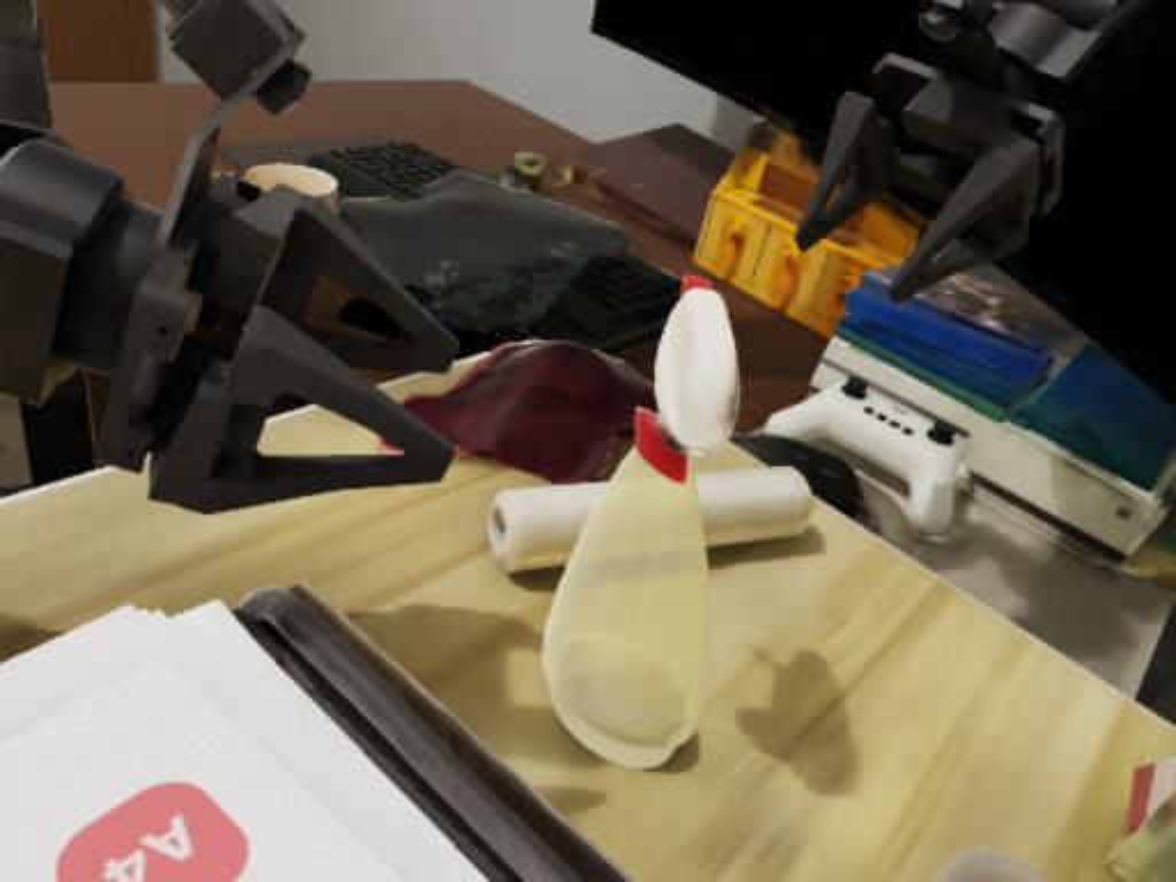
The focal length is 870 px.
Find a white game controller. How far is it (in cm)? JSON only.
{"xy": [880, 419], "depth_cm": 70.3}
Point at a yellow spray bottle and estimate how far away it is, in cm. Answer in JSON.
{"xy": [619, 612], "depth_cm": 35.8}
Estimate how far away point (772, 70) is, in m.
0.976
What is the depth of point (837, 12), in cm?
87.8
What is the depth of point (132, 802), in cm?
17.3
